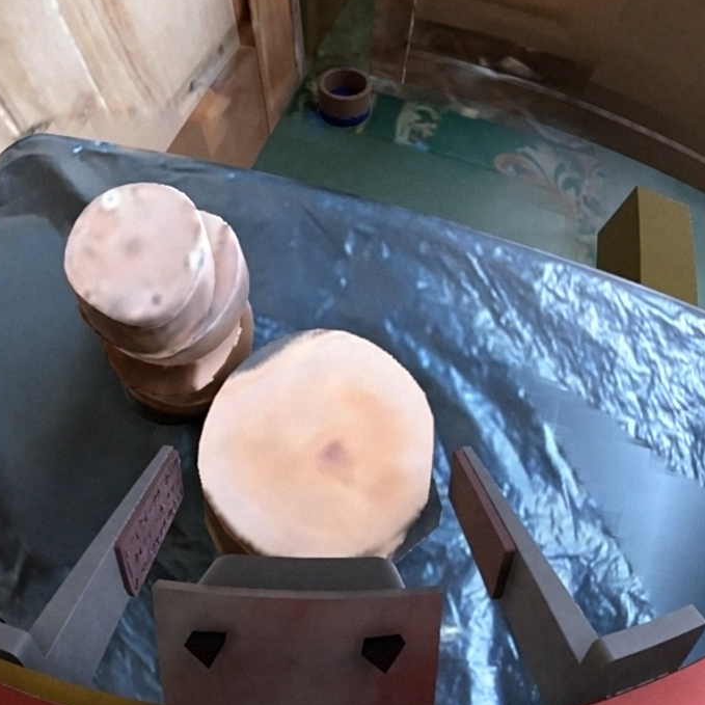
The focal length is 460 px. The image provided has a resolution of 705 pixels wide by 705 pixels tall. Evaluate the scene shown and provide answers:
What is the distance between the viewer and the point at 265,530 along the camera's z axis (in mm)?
143

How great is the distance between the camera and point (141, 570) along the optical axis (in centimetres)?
11.0

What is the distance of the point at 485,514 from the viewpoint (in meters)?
0.121

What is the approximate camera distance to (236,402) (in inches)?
6.12

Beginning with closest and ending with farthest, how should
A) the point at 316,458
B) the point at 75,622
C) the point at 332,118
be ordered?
the point at 75,622, the point at 316,458, the point at 332,118

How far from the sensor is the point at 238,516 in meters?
0.144

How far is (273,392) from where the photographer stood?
0.157m

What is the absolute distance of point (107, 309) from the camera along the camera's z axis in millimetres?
122

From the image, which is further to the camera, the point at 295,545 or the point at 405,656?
the point at 295,545

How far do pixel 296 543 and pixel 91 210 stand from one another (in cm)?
13.0

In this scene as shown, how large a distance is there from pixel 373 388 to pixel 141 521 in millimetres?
87

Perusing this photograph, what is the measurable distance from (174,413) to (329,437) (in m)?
0.069

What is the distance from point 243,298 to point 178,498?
7.4 cm

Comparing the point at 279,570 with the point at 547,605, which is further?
the point at 547,605

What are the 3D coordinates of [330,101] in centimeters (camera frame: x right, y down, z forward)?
(-3.3, -41.7, 69.0)

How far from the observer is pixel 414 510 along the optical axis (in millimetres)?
147

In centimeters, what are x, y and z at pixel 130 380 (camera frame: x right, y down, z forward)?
(-8.0, 1.2, 15.4)
